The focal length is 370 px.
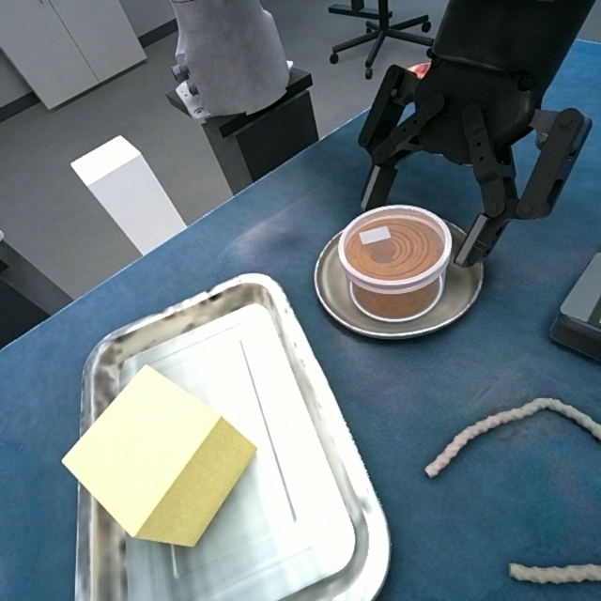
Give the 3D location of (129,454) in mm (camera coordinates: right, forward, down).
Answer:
(-96, 209, 86)

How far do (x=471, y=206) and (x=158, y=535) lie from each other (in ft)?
1.172

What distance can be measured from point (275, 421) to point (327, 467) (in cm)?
4.9

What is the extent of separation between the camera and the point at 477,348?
10.72 inches

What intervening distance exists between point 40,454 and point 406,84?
403mm

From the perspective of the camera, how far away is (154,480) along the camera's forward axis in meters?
0.197

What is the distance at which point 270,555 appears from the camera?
22.4 cm

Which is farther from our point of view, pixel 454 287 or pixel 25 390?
pixel 25 390

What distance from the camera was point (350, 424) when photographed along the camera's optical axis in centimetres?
26.1

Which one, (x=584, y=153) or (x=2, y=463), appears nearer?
(x=2, y=463)

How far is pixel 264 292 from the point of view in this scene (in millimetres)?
331

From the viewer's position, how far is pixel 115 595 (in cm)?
22.5

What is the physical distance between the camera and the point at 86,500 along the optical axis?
0.251 meters

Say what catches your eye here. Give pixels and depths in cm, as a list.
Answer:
- rope (513, 416): 23.6 cm
- round container (405, 242): 27.5 cm
- pale yellow sponge cube (169, 443): 20.7 cm

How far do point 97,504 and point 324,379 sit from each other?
17.3cm

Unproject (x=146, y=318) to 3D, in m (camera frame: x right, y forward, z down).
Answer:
(-0.138, 0.336, 0.016)

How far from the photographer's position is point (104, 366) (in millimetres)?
324
